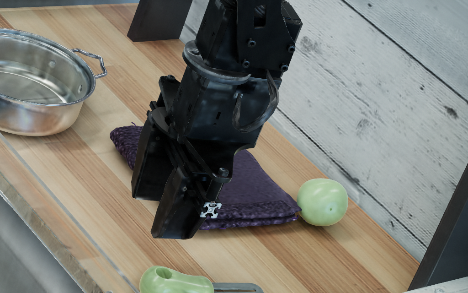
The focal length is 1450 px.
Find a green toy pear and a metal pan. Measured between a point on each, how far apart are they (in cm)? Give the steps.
Green toy pear: at (330, 196), depth ≈ 96.0 cm
Metal pan: at (53, 74), depth ≈ 102.0 cm
Offset across the image ≈ 20.9 cm
Depth offset = 102.0 - 96.0 = 6.0 cm
Distance = sqrt(offset across the image^2 + depth offset^2) = sqrt(20.9^2 + 6.0^2) = 21.7 cm
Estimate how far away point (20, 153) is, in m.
0.94
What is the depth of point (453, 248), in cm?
91.3
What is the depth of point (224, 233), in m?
0.94
